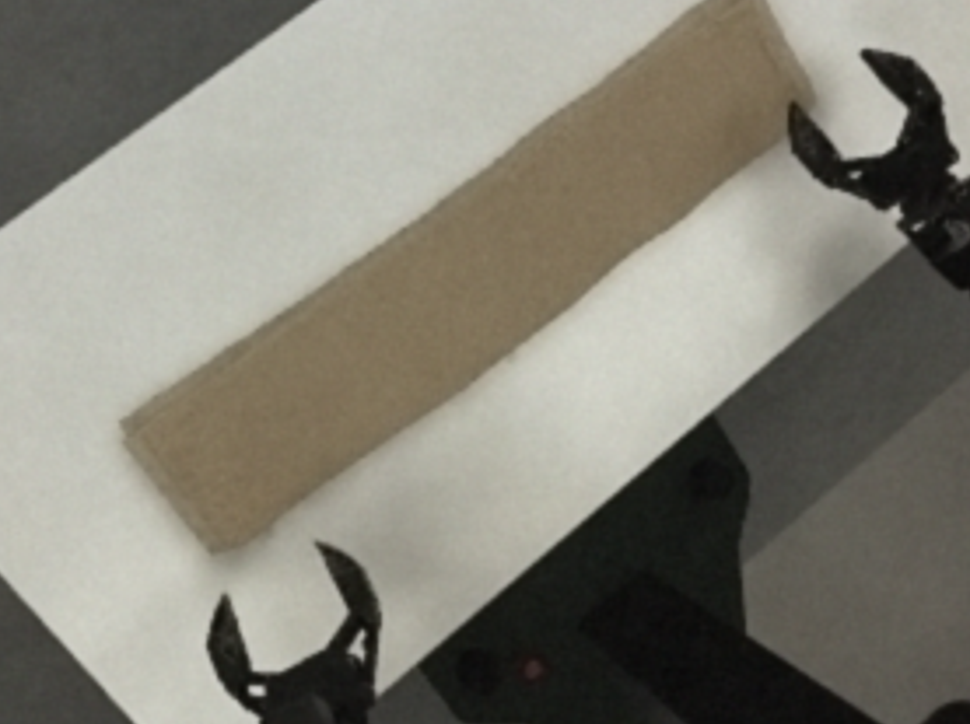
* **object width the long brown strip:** 0.167 meters
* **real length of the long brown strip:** 0.788 meters
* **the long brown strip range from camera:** 1.054 meters
